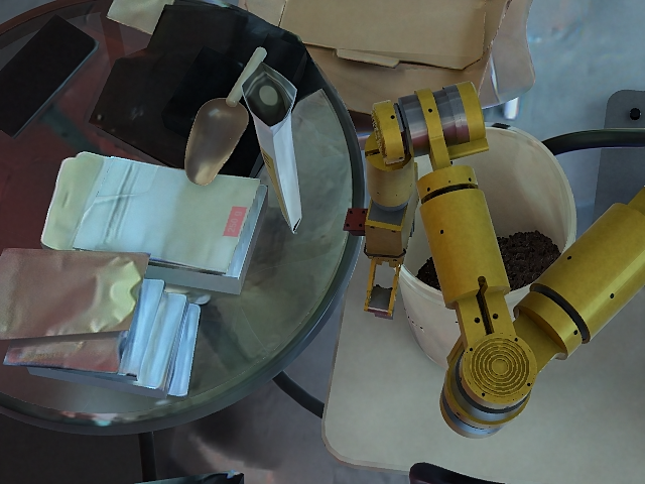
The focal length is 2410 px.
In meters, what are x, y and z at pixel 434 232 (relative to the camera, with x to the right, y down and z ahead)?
(0.111, -0.009, 2.371)

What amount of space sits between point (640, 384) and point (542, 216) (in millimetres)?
250

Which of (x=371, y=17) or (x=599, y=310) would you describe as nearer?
(x=599, y=310)

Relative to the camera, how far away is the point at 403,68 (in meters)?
3.13

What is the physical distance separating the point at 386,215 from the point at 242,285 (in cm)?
33.5

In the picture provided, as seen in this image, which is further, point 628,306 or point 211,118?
point 628,306

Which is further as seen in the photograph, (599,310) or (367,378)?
(367,378)

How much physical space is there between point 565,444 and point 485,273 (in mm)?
745

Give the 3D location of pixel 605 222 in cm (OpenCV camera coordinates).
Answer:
(28.7, -2.0, 244.6)

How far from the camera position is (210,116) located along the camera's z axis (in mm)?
2863

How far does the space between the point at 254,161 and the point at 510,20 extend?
577 mm

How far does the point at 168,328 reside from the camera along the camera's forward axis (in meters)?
2.76

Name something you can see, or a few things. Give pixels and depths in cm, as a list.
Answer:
- black phone [42, 78]: 296.9 cm
- bronze-brown scoop [222, 115]: 286.9 cm
- copper-brown foil pouch [35, 311]: 277.1 cm
- open pouch [273, 87]: 274.4 cm

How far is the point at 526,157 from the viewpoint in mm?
2959

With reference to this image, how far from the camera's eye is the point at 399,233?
2548 mm

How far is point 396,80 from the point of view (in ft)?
10.23

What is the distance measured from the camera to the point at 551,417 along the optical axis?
10.031ft

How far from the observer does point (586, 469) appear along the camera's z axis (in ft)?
9.92
